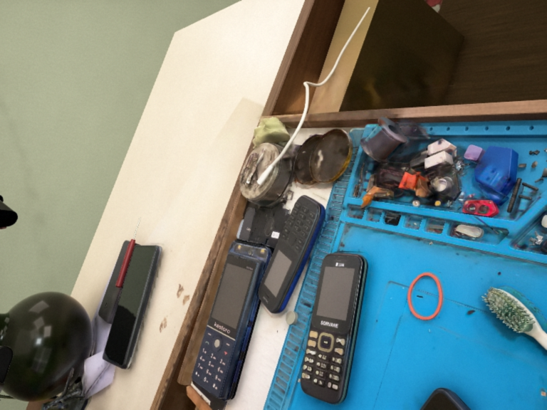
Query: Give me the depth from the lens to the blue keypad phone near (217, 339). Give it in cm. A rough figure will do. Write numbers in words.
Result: Forty-seven centimetres
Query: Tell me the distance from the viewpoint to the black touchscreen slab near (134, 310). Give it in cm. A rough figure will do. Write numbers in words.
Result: Sixty-five centimetres
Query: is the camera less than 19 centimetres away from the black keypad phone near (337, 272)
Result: No
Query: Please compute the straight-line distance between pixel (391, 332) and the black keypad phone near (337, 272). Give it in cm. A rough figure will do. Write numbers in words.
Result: Six centimetres
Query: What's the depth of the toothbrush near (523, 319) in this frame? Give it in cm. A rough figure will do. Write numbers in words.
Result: Twenty-five centimetres
